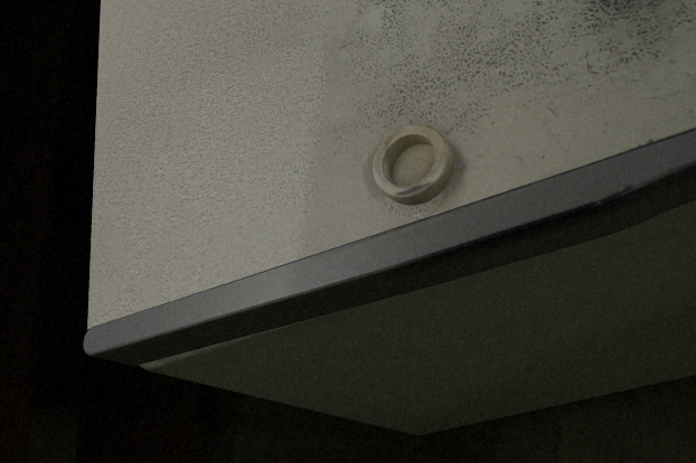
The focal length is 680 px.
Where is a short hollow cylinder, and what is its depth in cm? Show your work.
Location: (424, 151)
Endpoints: (386, 193), (443, 136)
Size in pixels = sqrt((443 - 386)**2 + (193 - 136)**2) = 81 px
Physical size ~ 6.2 cm
Depth = focal length * physical size / size in pixels = 680 * 6.2 / 81 = 52.0 cm
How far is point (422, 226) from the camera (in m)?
0.53
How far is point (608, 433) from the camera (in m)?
1.18
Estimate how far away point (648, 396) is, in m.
1.17
